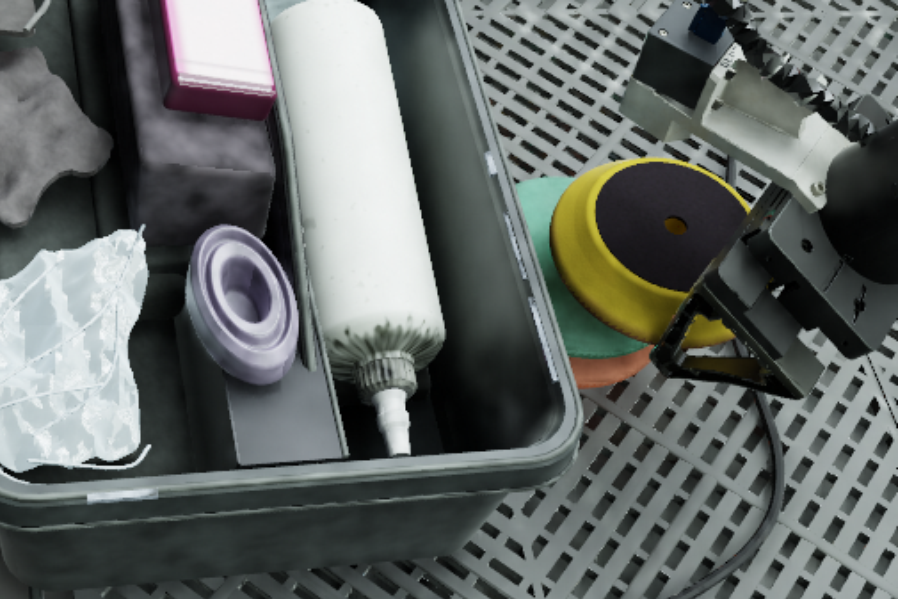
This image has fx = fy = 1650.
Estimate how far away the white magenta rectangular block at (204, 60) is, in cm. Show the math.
Real size ≈ 4.3 cm
Opposite edges: (156, 60), (270, 60)
Size in the image = 270 − 156 = 114 px
Distance from the camera = focal length × real size ÷ size in the image = 1650 × 4.3 ÷ 114 = 62.2 cm
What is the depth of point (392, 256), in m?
0.71
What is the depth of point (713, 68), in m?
0.63
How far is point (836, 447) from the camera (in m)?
0.79
